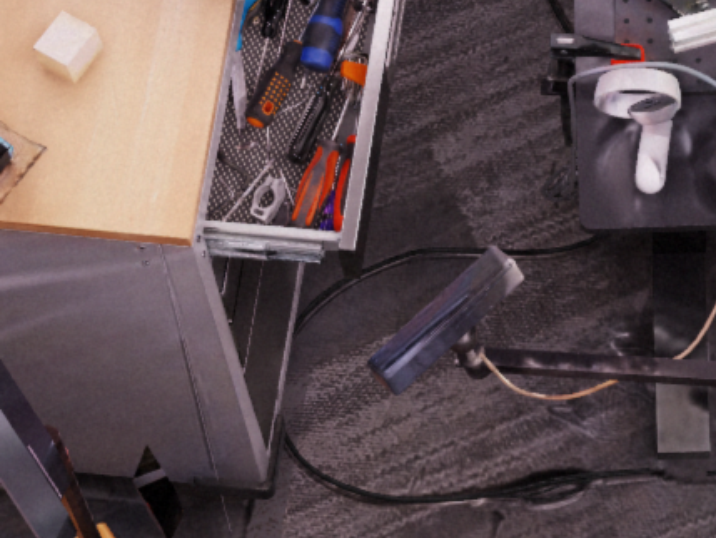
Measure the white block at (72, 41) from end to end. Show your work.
Physical size ≈ 6.5 cm
Edge pixels: (50, 70), (87, 23)
Size in the image = sqrt((87 - 50)^2 + (70 - 23)^2) = 60 px
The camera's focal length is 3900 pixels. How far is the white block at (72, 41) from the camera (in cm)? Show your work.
Depth = focal length * physical size / size in the image = 3900 * 6.5 / 60 = 422.5 cm
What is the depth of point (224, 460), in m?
4.565
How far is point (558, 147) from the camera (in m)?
5.011
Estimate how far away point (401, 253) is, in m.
4.952
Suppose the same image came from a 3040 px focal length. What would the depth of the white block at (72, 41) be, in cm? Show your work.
Depth = focal length * physical size / size in the image = 3040 * 6.5 / 60 = 329.3 cm
